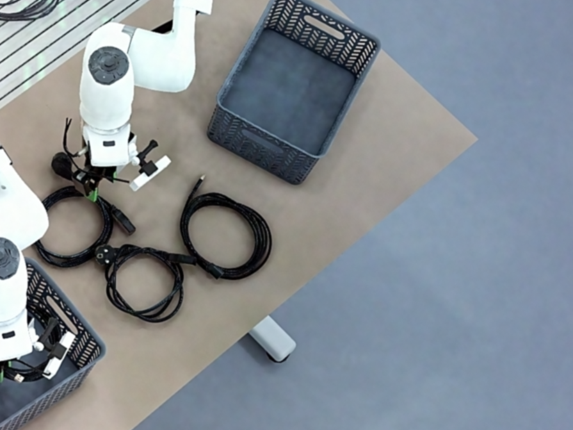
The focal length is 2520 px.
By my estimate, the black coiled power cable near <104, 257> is 4.44 m from the camera.
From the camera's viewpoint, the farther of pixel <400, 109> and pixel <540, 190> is pixel <540, 190>.
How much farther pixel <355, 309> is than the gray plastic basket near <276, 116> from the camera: 0.91 m.
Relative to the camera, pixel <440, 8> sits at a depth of 6.06 m.
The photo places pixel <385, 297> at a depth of 5.65 m.
